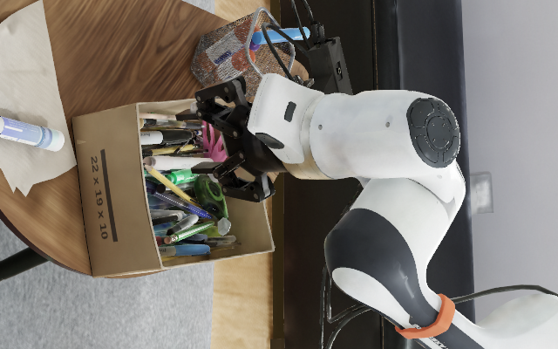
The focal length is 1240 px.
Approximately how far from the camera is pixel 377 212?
122.0cm

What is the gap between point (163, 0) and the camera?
1.683 metres

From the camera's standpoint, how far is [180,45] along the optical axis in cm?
169.9

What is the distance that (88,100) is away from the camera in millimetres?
1523

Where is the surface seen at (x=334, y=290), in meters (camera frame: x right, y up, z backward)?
(0.147, -0.307, -3.307)

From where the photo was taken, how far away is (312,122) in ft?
4.097

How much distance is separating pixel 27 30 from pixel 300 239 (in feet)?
6.569

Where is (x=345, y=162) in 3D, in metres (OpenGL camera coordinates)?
(0.066, 0.012, -1.232)

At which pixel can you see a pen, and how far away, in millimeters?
(200,126), 1622 millimeters

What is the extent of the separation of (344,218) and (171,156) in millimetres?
385

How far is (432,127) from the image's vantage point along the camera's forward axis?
46.79 inches

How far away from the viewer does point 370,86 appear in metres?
3.343

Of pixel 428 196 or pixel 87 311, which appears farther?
pixel 87 311

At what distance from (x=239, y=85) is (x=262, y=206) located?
30.2 centimetres

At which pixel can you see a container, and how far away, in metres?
[198, 74], 1.704 metres

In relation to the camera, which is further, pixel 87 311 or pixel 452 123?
pixel 87 311

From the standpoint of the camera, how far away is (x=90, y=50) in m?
1.541

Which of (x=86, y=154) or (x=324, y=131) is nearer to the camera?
(x=324, y=131)

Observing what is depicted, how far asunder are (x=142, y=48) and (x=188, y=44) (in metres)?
0.103
